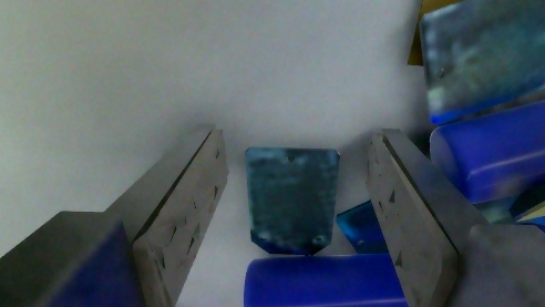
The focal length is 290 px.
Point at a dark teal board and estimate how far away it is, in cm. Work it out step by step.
Location: (308, 191)
Opposite edges: (248, 200), (335, 202)
Size in the image = sqrt((335 - 248)**2 + (202 - 200)**2) = 87 px
Actual size ~ 2.4 cm
Depth = focal length * actual size / size in the image = 290 * 2.4 / 87 = 8.0 cm
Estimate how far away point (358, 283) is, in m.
0.076
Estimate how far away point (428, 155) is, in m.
0.078
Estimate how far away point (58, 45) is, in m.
0.068
